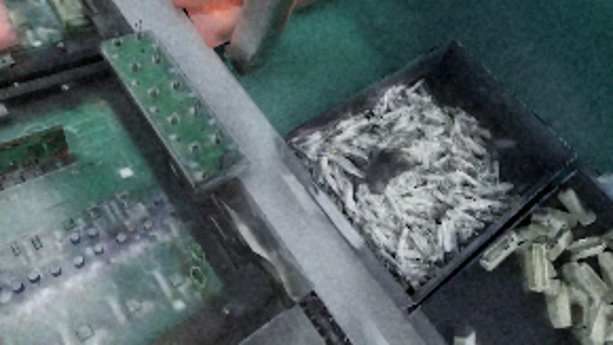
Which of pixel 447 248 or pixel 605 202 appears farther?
pixel 605 202

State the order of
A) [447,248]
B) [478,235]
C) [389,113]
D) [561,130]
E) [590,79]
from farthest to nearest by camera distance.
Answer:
1. [590,79]
2. [561,130]
3. [389,113]
4. [478,235]
5. [447,248]

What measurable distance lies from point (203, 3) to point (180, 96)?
13.3cm

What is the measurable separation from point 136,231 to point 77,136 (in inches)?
3.92

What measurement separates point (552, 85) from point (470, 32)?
0.11m

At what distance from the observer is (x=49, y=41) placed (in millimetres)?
431

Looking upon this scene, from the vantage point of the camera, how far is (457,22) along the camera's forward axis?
20.03 inches

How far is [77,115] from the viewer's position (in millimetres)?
399

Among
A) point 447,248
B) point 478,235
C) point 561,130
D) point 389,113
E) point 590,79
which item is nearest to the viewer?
point 447,248

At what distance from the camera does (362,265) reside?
0.38 meters

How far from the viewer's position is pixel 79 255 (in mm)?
344

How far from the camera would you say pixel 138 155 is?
0.39m

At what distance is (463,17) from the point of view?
1.681 ft

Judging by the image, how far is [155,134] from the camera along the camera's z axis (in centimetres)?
37.6

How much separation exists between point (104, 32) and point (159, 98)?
3.89 inches

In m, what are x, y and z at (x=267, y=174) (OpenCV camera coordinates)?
(-0.032, 0.001, 0.399)

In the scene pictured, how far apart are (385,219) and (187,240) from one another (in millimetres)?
157

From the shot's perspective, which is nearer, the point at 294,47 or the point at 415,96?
the point at 415,96

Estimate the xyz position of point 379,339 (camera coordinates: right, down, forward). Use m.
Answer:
(0.055, 0.122, 0.350)

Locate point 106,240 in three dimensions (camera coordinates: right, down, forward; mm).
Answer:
(-145, 48, 353)

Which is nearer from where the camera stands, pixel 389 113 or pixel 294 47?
pixel 389 113

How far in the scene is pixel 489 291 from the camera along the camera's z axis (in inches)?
14.81

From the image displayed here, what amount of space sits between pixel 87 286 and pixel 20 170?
10.7 cm
